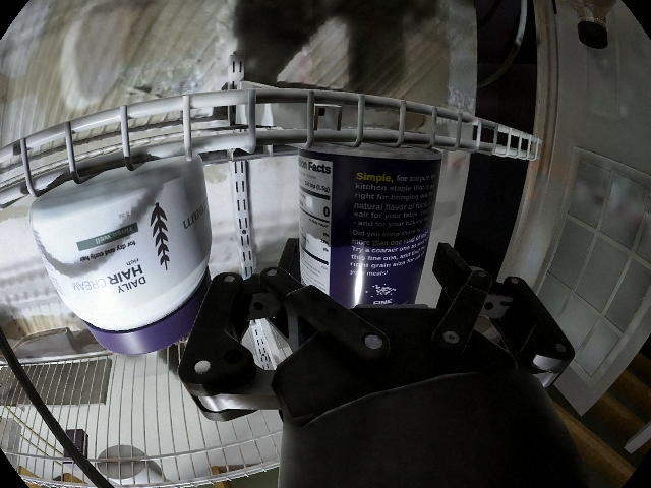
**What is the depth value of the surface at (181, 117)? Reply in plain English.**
In camera coordinates, the surface at (181, 117) has a depth of 32.6 cm.

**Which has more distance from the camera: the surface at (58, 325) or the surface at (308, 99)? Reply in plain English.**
For the surface at (308, 99) versus the surface at (58, 325), the deeper object is the surface at (58, 325).

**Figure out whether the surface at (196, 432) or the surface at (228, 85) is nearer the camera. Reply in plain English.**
Between the surface at (228, 85) and the surface at (196, 432), the one more in the foreground is the surface at (228, 85).

